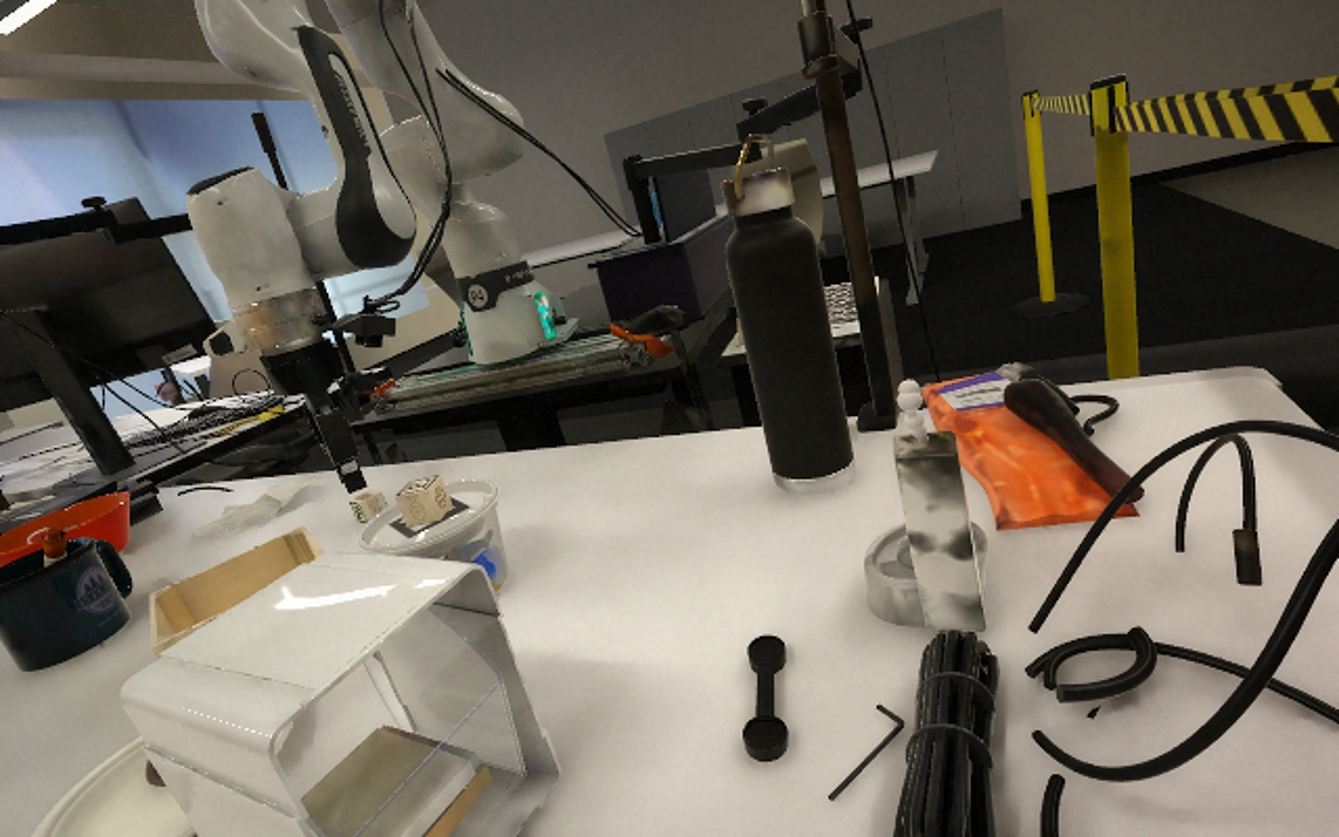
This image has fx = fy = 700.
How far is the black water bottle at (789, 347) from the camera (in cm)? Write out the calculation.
Actual size ~ 23.9 cm
Edge pixels: (762, 211), (819, 493)
Size in pixels = sqrt((819 - 762)**2 + (493 - 211)**2) = 288 px
Distance from the camera = focal length * actual size / size in pixels = 700 * 23.9 / 288 = 58.1 cm
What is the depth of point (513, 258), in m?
1.117
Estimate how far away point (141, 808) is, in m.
0.441
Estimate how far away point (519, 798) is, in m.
0.366
